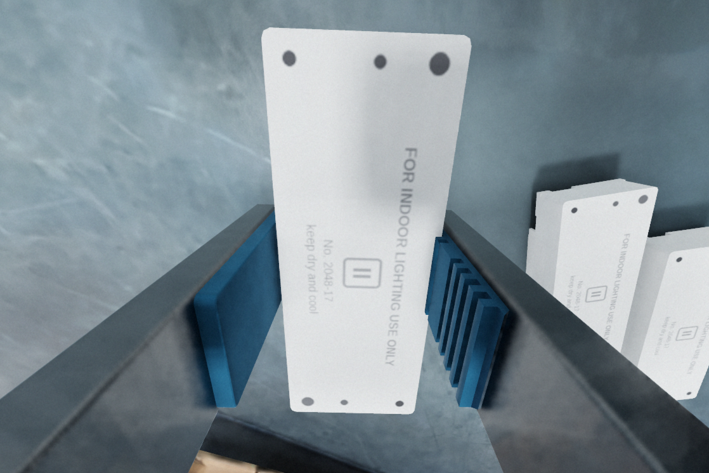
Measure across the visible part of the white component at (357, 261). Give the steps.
Real span ~ 9.3 cm
Edge pixels: (352, 412), (366, 31)
Span in pixels = sqrt((366 - 352)**2 + (412 - 31)**2) = 381 px
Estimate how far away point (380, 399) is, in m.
0.087
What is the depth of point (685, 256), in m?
0.130
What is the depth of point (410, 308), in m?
0.074
